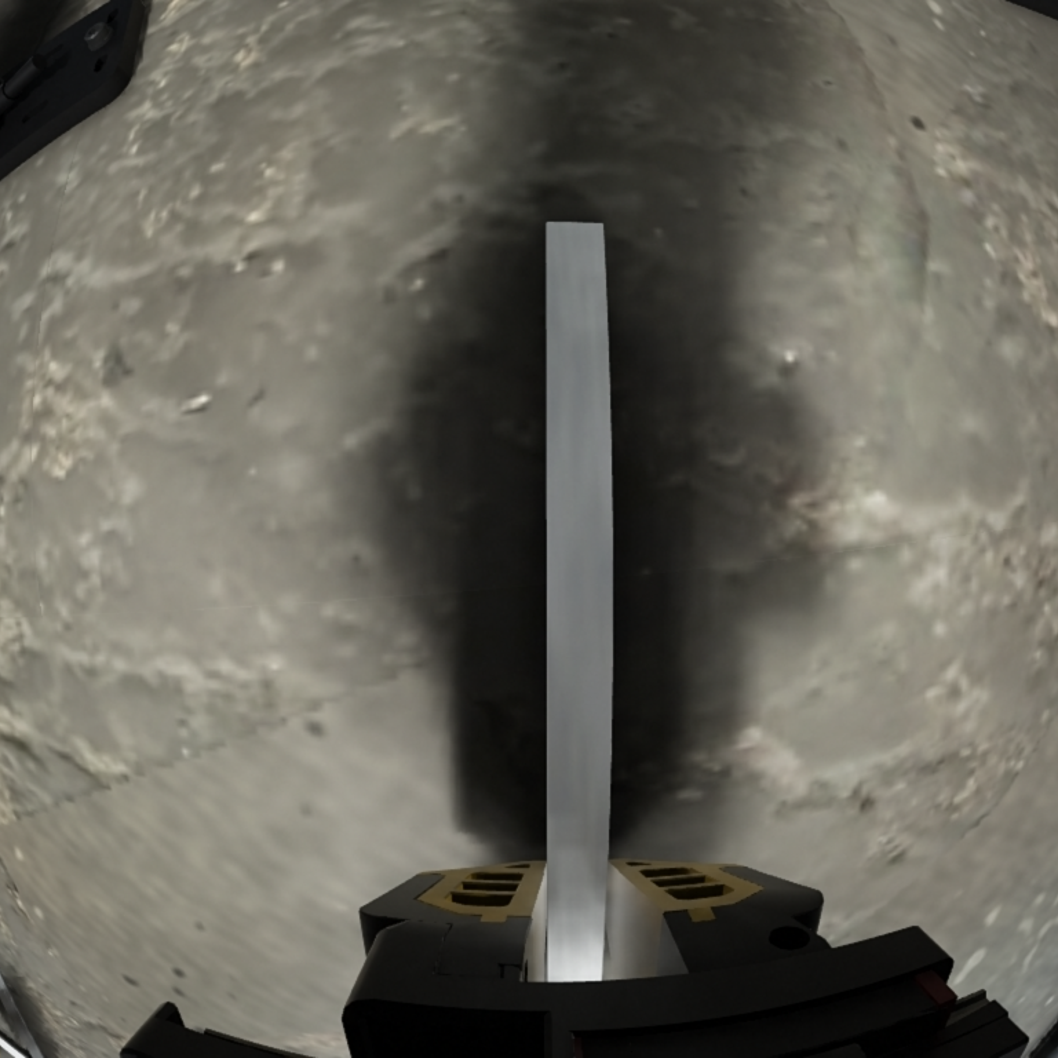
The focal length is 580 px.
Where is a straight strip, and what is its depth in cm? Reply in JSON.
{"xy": [584, 532], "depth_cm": 12.4}
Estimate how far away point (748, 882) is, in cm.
8.4
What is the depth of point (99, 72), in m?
0.119
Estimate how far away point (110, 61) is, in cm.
11.9
